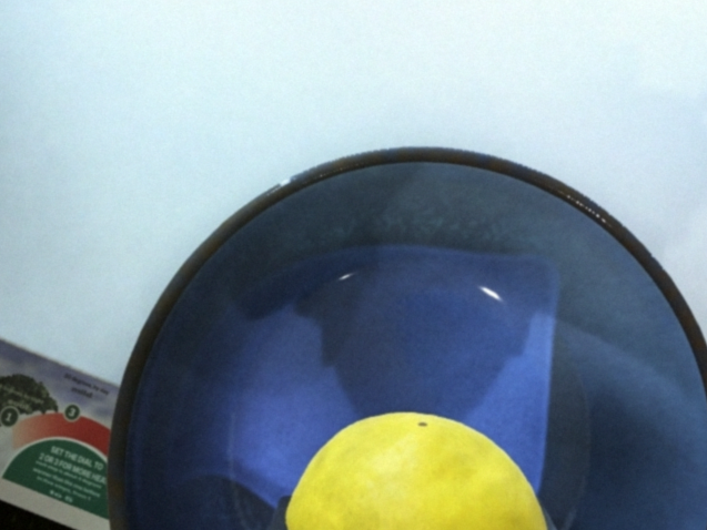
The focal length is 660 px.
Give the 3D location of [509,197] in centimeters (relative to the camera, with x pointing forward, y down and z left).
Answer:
(21.6, -2.2, -5.1)

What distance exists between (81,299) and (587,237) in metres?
0.18

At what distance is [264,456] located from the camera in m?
0.24

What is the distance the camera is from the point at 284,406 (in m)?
0.24

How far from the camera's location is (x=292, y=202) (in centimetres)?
20.6

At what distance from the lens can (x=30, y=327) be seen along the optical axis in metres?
0.25

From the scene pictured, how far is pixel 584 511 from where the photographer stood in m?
0.23

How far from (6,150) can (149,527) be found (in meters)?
0.15

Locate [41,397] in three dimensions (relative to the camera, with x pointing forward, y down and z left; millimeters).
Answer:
(407, 80, 189)

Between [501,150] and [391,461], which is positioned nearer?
[391,461]

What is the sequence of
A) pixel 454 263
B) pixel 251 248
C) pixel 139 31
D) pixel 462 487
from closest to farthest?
pixel 462 487, pixel 251 248, pixel 454 263, pixel 139 31

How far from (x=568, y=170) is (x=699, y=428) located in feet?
0.38

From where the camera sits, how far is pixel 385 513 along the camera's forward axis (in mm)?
142

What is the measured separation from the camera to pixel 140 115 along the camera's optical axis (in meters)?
0.26

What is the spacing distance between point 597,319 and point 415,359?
2.65 inches

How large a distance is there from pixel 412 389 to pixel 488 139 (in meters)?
0.11

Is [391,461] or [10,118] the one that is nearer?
[391,461]

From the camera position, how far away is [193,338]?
0.21m

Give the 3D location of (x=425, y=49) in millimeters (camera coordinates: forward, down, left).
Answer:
(276, -90, -30)

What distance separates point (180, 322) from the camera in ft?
0.67

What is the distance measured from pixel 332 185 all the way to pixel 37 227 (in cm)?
12.4

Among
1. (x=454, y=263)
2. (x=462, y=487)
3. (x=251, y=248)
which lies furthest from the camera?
(x=454, y=263)

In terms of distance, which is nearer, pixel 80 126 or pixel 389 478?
pixel 389 478
